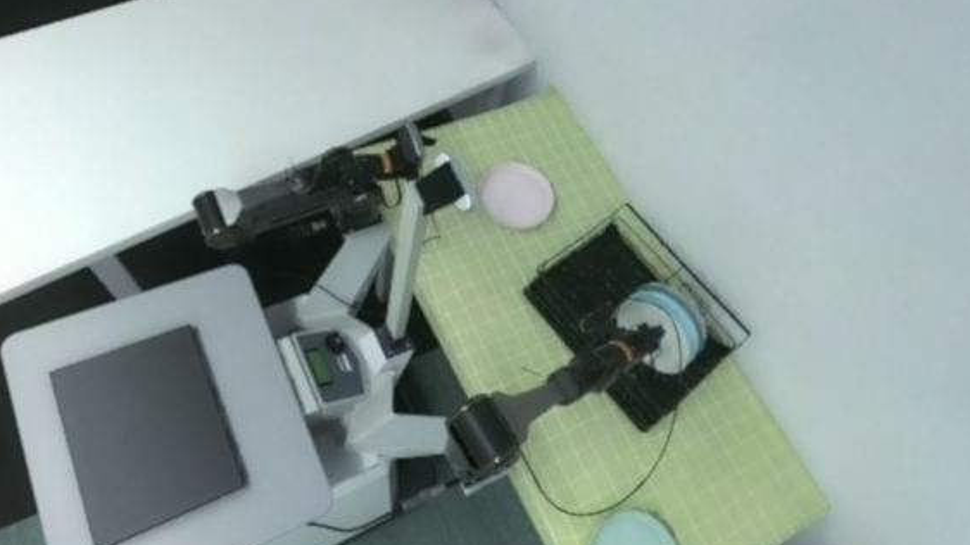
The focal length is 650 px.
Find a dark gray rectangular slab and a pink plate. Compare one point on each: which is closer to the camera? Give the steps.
Dark gray rectangular slab: at (170, 430), depth ≈ 111.4 cm
Pink plate: at (525, 188), depth ≈ 159.0 cm
Comparison: 111.4 < 159.0
Answer: dark gray rectangular slab
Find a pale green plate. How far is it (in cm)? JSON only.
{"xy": [620, 544], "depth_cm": 126.1}
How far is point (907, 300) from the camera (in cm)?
106.7
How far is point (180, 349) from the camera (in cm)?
117.5
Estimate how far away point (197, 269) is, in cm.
208.4
